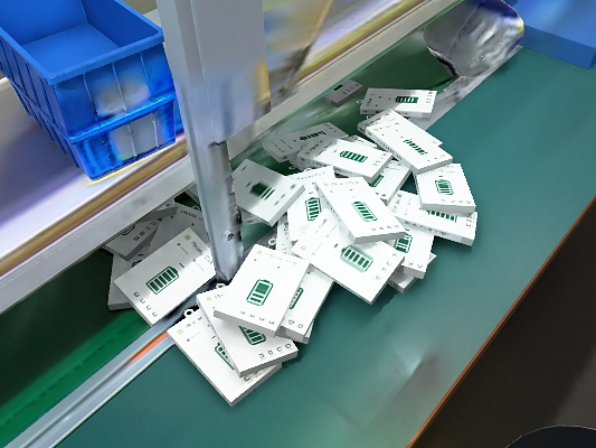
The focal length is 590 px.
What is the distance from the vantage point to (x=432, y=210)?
0.865 m

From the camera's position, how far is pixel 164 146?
25.80 inches

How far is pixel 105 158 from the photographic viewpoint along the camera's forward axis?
61.0cm

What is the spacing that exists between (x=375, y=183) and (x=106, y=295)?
0.423 metres

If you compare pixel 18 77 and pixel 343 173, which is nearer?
pixel 18 77

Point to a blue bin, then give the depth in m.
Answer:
(138, 132), 0.618 m

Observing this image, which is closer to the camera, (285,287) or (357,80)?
(285,287)

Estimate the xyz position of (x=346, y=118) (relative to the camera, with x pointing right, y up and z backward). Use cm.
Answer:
(9.1, 19.9, -110.8)

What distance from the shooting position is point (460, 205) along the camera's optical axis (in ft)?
2.816

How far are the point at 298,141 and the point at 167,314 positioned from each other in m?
0.394

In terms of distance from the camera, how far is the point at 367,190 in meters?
0.846

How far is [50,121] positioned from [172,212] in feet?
0.931

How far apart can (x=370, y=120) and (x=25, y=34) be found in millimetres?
579

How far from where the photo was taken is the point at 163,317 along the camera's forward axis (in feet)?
2.553

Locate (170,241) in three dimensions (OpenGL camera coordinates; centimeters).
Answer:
(-17.8, -2.4, -82.4)

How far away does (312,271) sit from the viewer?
78.6 centimetres

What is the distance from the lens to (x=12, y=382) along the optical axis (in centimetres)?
73.4

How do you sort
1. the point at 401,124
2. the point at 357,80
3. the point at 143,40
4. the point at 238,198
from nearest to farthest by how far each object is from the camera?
1. the point at 143,40
2. the point at 238,198
3. the point at 401,124
4. the point at 357,80
